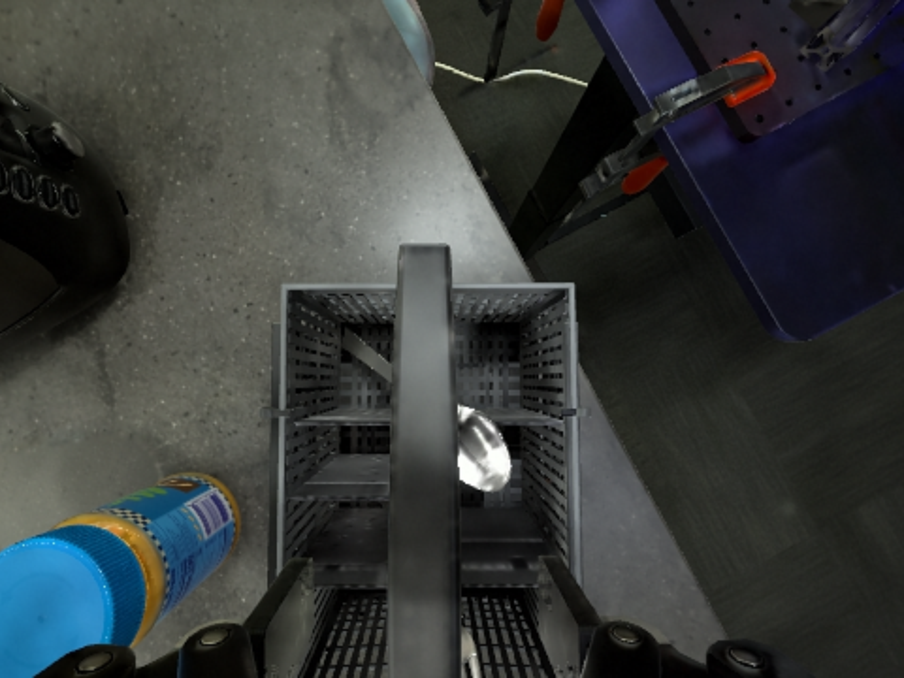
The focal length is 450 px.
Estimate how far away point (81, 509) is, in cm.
33.2
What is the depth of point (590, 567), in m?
0.330
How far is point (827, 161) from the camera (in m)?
0.344
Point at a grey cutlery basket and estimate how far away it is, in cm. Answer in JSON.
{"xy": [430, 558], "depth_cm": 12.1}
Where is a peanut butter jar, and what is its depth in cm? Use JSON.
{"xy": [164, 530], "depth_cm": 24.9}
